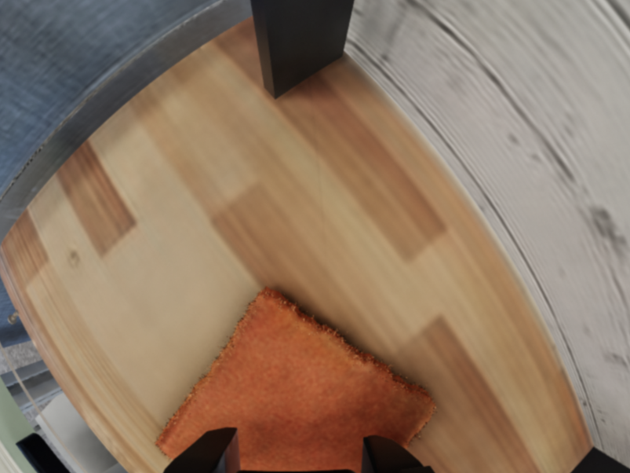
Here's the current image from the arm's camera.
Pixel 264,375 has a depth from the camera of 13.0 centimetres.
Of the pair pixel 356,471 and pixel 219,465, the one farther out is pixel 356,471.
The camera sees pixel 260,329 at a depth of 13.2 centimetres.
